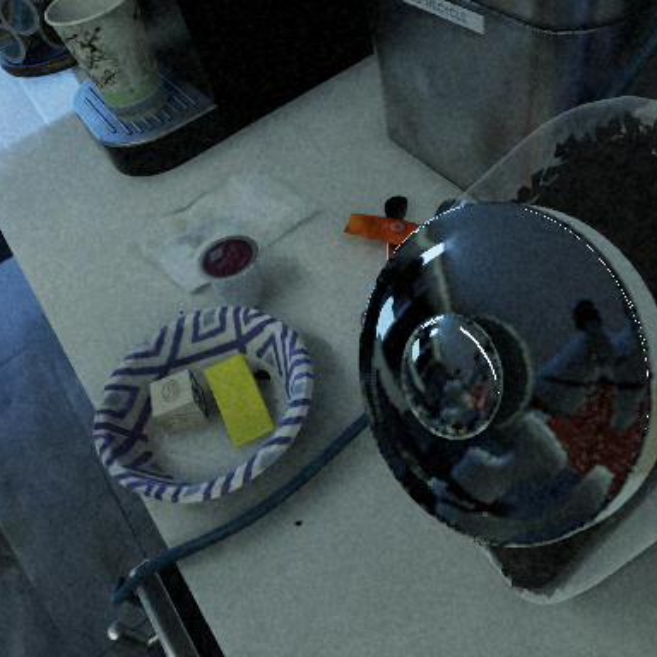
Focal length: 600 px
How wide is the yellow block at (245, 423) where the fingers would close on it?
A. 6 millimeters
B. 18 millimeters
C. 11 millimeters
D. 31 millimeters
D
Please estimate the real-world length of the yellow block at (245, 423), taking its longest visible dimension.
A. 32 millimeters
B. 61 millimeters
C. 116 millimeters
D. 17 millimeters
B
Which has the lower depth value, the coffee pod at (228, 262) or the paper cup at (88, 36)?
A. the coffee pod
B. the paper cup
A
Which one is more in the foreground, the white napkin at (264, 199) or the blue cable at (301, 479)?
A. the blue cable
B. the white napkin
A
